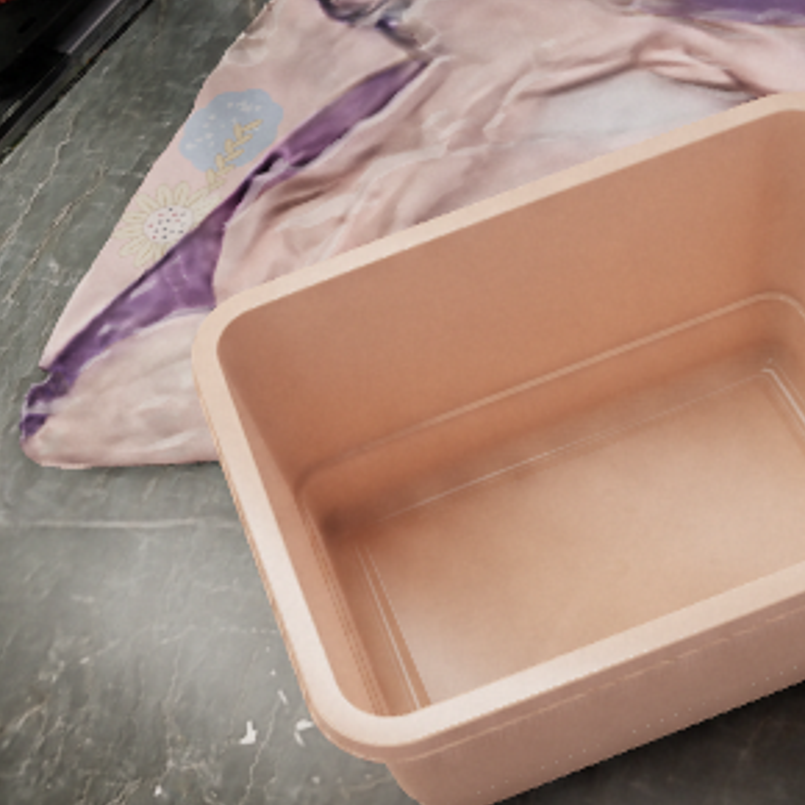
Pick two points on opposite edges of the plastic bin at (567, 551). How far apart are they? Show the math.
Physical size ≈ 23.1 cm
Edge pixels: (551, 175), (758, 699)
Size in the image = √((758 - 551)² + (699 - 175)²) = 563 px
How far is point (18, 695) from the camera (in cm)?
68.0
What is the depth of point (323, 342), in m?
0.617
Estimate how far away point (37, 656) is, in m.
0.690
